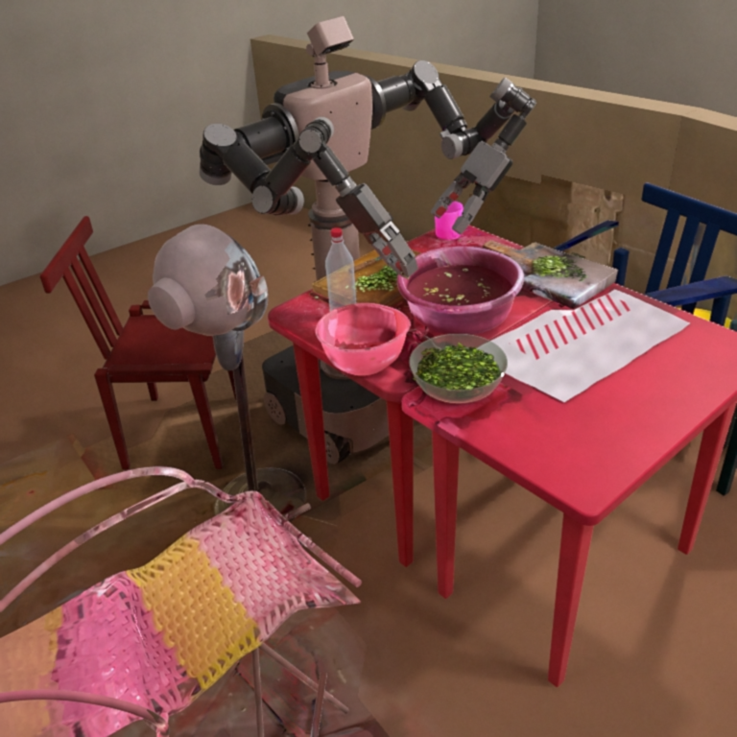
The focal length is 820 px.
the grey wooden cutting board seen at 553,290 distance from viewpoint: 2.37 meters
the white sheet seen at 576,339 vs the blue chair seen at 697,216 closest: the white sheet
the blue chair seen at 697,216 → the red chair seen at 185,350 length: 1.82 meters
